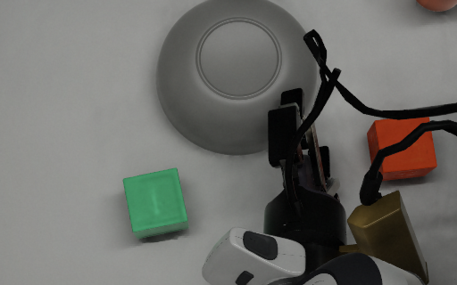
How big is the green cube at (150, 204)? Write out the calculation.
Physical size ≈ 5.5 cm
Edges: (128, 209), (183, 197)
Apparent size = √((183 − 128)² + (209 − 197)²) = 56 px
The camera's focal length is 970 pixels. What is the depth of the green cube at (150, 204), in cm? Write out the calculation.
Depth = focal length × physical size / apparent size = 970 × 5.5 / 56 = 95.3 cm
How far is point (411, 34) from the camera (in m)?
1.04
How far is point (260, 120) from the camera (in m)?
0.96
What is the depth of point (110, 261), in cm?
98.4
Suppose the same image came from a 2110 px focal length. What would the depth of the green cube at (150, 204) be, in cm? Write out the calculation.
Depth = focal length × physical size / apparent size = 2110 × 5.5 / 56 = 207.2 cm
